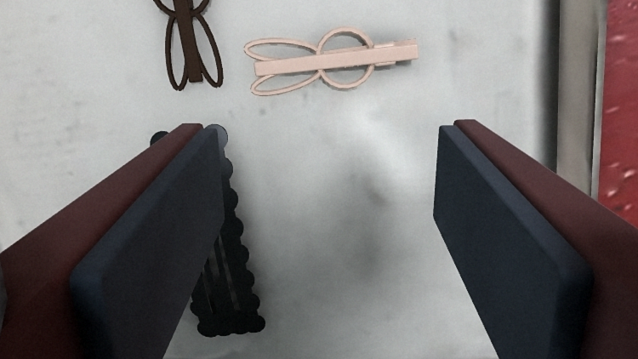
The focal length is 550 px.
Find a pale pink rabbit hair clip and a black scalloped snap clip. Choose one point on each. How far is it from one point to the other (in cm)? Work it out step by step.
Pale pink rabbit hair clip: pixel (348, 59), depth ~ 17.3 cm
Black scalloped snap clip: pixel (224, 319), depth ~ 21.5 cm
Offset in the image plane ~ 10.2 cm
Depth offset = 21.5 - 17.3 = 4.2 cm
Total distance = sqrt(offset in the image plane**2 + depth offset**2) = sqrt(10.2**2 + 4.2**2) = 11.0 cm
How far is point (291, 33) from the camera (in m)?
0.177
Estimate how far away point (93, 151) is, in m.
0.194
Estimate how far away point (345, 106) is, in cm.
18.6
